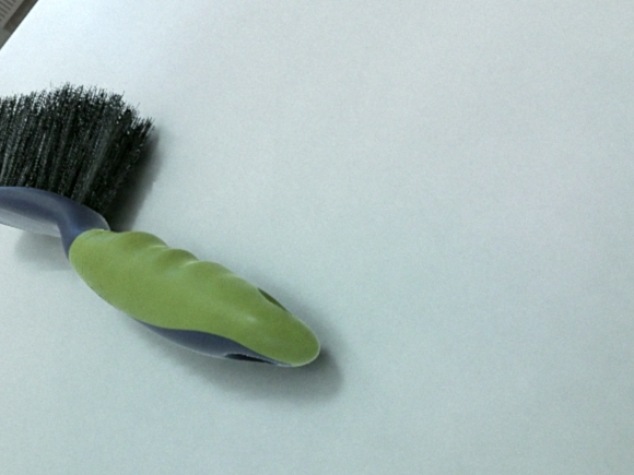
In this image, the depth of the spot at pixel column 318, row 416 is roughly 12.3 cm.
The vector from the brush located at column 220, row 310 to the spot at pixel column 144, row 188 has a length of 13.3 cm.
The distance of the spot at pixel column 31, row 417 from the spot at pixel column 249, row 222 is about 13.7 cm.
The front-to-back separation from the brush located at column 220, row 310 back to the spot at pixel column 249, row 222 is 5.3 cm.
The additional distance from the camera to the spot at pixel column 13, row 351, beyond the spot at pixel column 31, row 417, is 3.5 cm.
